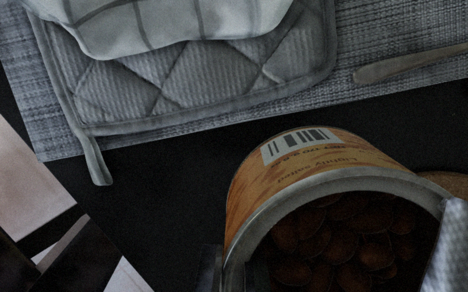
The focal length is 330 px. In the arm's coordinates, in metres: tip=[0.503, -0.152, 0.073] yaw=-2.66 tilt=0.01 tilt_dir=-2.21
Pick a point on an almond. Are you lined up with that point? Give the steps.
Almond: at (369, 252)
Spot straight below the gripper: (233, 243)
Gap right in the picture ≈ 0.054 m
Gap up in the picture ≈ -0.001 m
Picture right, in the arm's axes = (cos(yaw), sin(yaw)) = (cos(-2.66), sin(-2.66)) = (-0.886, -0.463)
Picture up, in the arm's axes = (-sin(yaw), cos(yaw)) = (0.463, -0.886)
Move = gap right * picture right + gap up * picture up = 0.054 * (-0.886, -0.463) + (-0.001) * (0.463, -0.886) = (-0.048, -0.024) m
New position = tip + move = (0.503, -0.152) + (-0.048, -0.024) = (0.455, -0.176) m
Length of the move = sqrt((-0.048)^2 + (-0.024)^2) = 0.054 m
Lined up (within 0.02 m)? 0.054 >= 0.02, so no
